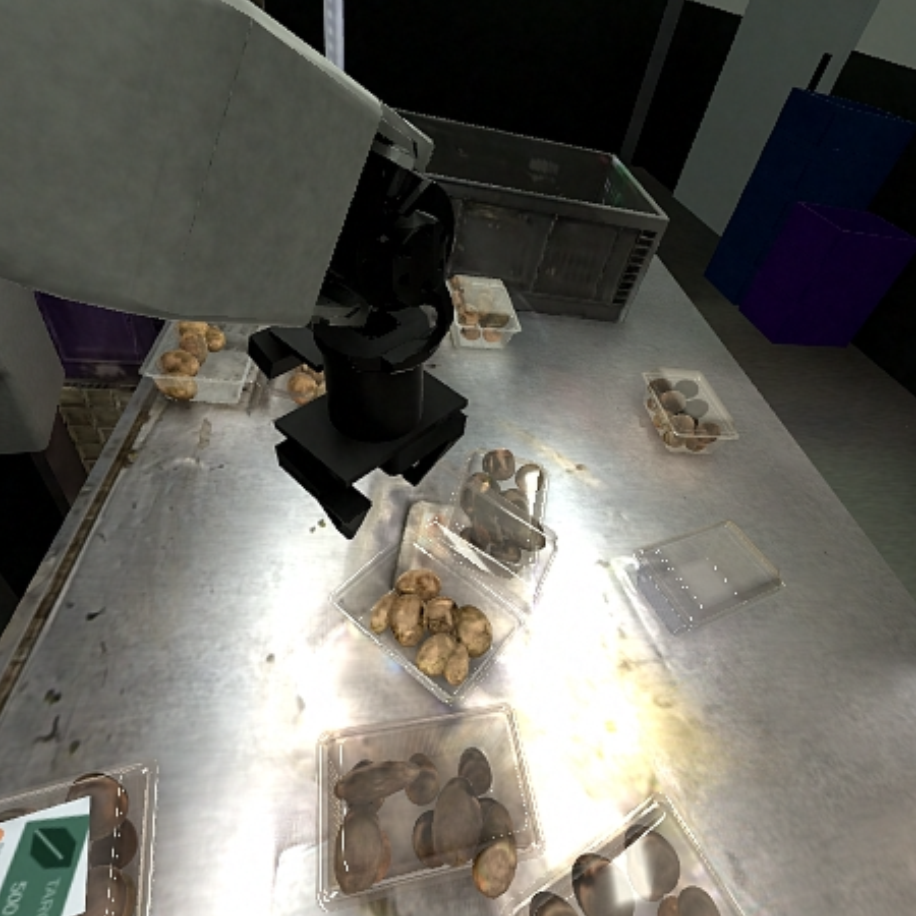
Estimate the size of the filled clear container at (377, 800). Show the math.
True span ≈ 16.1 cm
Edge pixels: (315, 814), (535, 797)
Apparent span = √((535 − 315)² + (814 − 797)²) = 221 px
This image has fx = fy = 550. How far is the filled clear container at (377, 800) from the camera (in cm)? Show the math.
Distance from the camera = focal length × true span ÷ apparent span = 550 × 16.1 ÷ 221 = 40.1 cm
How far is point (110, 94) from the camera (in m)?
0.129
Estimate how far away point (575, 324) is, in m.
1.130
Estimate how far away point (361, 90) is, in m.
0.186
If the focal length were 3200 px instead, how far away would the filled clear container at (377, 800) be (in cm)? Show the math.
Distance from the camera = focal length × true span ÷ apparent span = 3200 × 16.1 ÷ 221 = 233.1 cm
